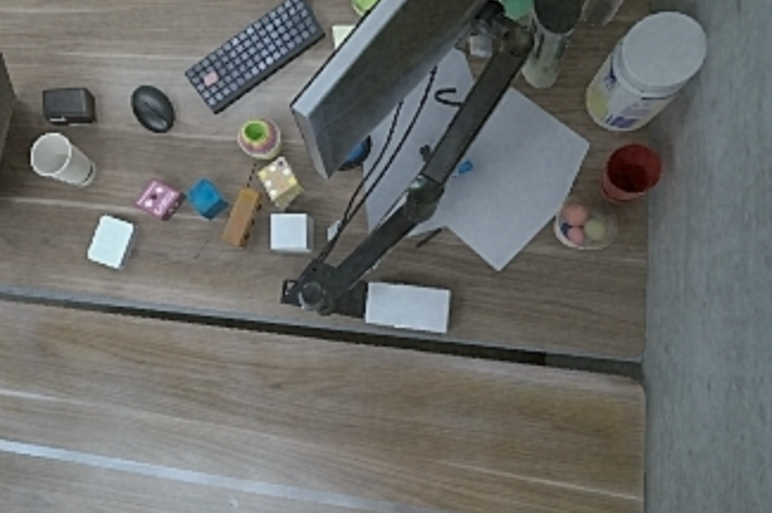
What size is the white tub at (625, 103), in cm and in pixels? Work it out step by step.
True size ≈ 21.9 cm
Opposite edges: (595, 120), (694, 21)
Apparent size = √((694 - 595)² + (120 - 21)²) = 140 px
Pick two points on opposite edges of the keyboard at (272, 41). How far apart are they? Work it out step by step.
True size ≈ 28.0 cm
Opposite edges: (199, 94), (313, 13)
Apparent size = √((313 - 199)² + (94 - 13)²) = 140 px
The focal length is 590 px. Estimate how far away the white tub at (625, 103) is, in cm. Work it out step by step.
Depth = focal length · true size / apparent size = 590 · 21.9 / 140 = 92.3 cm
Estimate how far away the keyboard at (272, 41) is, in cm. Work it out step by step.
Depth = focal length · true size / apparent size = 590 · 28.0 / 140 = 118.0 cm
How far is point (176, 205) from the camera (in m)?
1.17
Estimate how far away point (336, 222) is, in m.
1.11
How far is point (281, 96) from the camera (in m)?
1.18
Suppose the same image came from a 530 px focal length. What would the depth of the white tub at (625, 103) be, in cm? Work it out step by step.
Depth = focal length · true size / apparent size = 530 · 21.9 / 140 = 82.9 cm
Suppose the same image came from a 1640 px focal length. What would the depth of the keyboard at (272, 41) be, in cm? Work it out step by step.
Depth = focal length · true size / apparent size = 1640 · 28.0 / 140 = 328.0 cm
